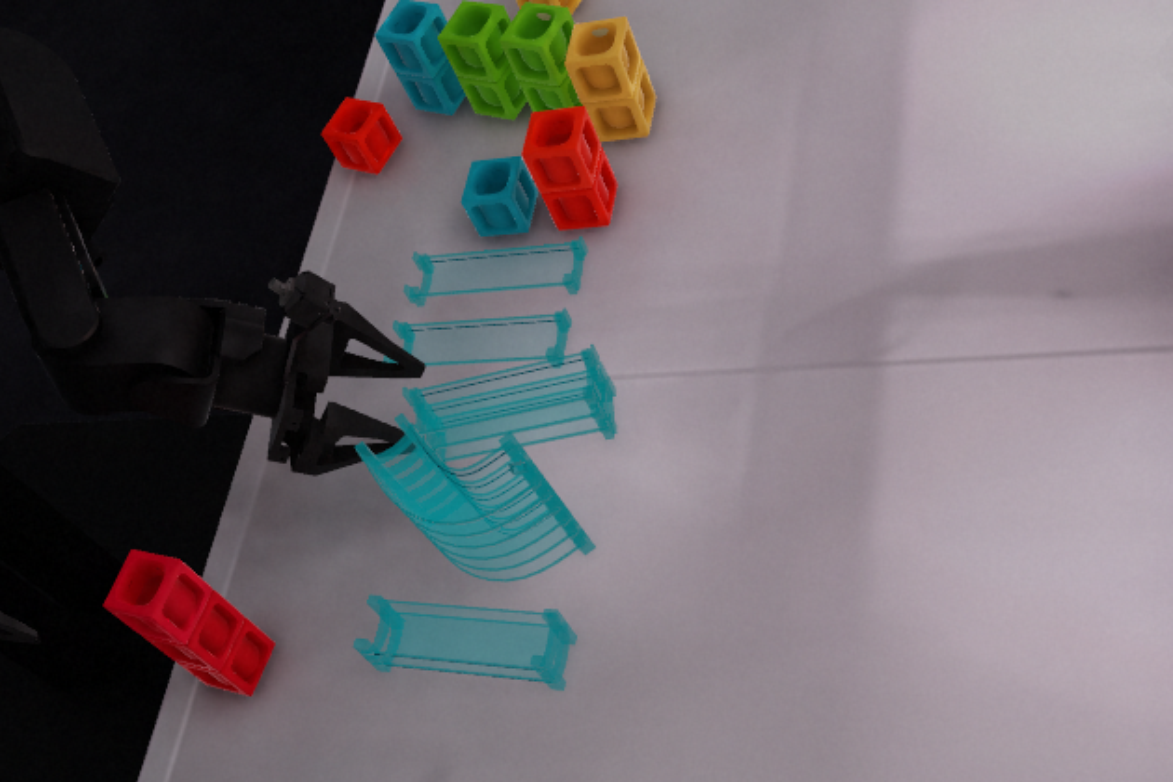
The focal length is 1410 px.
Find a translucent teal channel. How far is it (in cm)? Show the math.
Position in the image: (485, 390)
Endpoints: (415, 417), (597, 375)
Size in the image = √((597 - 415)² + (417 - 375)²) = 187 px
Actual size ≈ 14.0 cm
Depth = focal length · actual size / size in the image = 1410 · 14.0 / 187 = 105.6 cm
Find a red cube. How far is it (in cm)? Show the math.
Position in the image: (175, 591)
Endpoints: (117, 575), (199, 616)
Size in the image = √((199 - 117)² + (616 - 575)²) = 92 px
Actual size ≈ 6.0 cm
Depth = focal length · actual size / size in the image = 1410 · 6.0 / 92 = 92.0 cm
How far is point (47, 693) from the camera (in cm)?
167.7
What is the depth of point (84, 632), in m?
1.63
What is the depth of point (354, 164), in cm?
125.6
